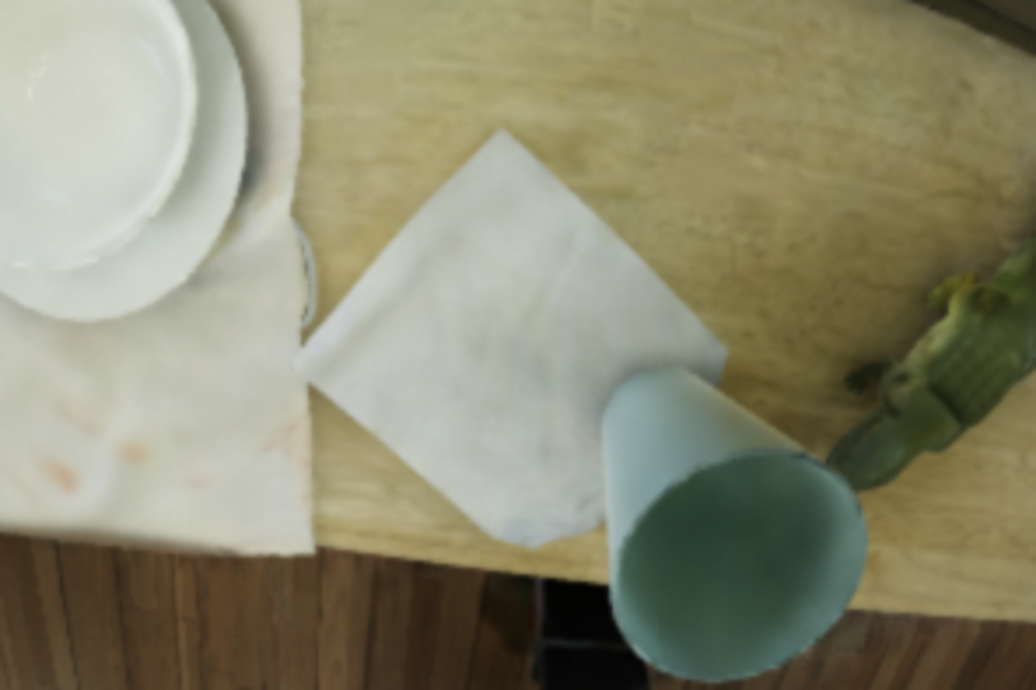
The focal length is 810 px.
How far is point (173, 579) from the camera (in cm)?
153.1
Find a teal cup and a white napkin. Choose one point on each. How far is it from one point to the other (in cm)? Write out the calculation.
Teal cup: pixel (684, 562), depth ≈ 31.5 cm
White napkin: pixel (533, 295), depth ≈ 34.3 cm
Gap in the image plane ≈ 12.6 cm
Depth gap = 34.3 - 31.5 = 2.8 cm
Distance = √(gap in the image plane² + depth gap²) = √(12.6² + 2.8²) = 12.9 cm
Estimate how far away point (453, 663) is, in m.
1.540
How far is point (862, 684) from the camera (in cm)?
147.9
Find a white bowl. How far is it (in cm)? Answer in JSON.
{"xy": [71, 57], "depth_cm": 31.3}
